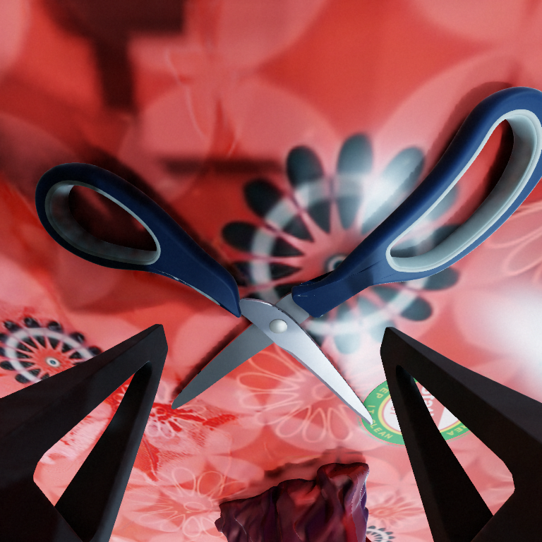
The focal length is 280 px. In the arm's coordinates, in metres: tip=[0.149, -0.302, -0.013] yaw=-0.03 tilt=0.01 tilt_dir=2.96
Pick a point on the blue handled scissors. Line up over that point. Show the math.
Blue handled scissors: at (304, 300)
Spot straight below the gripper: (274, 315)
Offset right in the image: about 0.014 m
Offset up in the image: about 0.010 m
Image right, in the arm's axes = (cos(yaw), sin(yaw)) = (cos(-0.03), sin(-0.03)) = (1.000, -0.030)
Image up, in the arm's axes = (-sin(yaw), cos(yaw)) = (0.030, 1.000)
Move = offset right * image right + offset up * image up = 0.014 * (1.000, -0.030) + 0.010 * (0.030, 1.000) = (0.014, 0.010) m
Target = tip + move = (0.149, -0.302) + (0.014, 0.010) = (0.163, -0.292) m
Distance to move = sqrt(0.014^2 + 0.010^2) = 0.017 m
Lined up already (within 0.02 m)? 0.017 < 0.02, so yes
